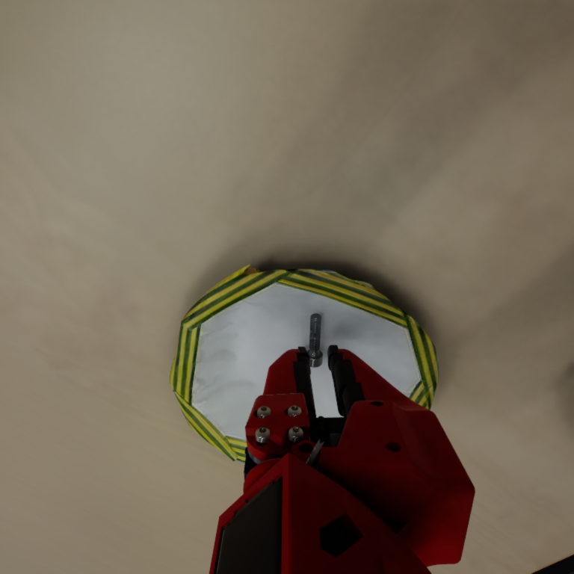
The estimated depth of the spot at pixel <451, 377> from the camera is 23.3 cm.
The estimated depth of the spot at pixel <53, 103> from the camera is 18.2 cm.
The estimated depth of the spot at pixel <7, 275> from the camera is 22.8 cm.
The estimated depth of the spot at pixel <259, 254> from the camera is 20.7 cm.
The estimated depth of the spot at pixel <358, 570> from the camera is 8.0 cm.
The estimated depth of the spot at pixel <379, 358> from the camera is 21.2 cm.
